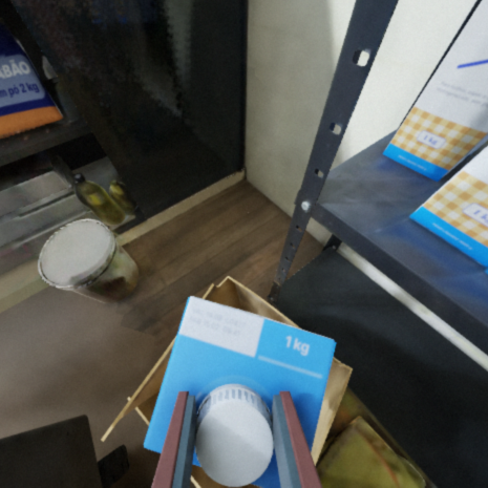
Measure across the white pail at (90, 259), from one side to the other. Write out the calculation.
Real size ≈ 20.2 cm
Opposite edges: (80, 293), (103, 222)
Size in the image = sqrt((103 - 80)^2 + (293 - 222)^2) = 75 px
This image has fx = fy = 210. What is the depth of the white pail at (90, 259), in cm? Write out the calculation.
Distance from the camera = focal length * real size / size in the image = 210 * 20.2 / 75 = 56.6 cm
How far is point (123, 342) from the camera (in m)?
0.620
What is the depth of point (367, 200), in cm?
24.9
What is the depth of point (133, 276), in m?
0.693
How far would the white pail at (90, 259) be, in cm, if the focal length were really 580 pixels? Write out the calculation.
Distance from the camera = focal length * real size / size in the image = 580 * 20.2 / 75 = 156.2 cm
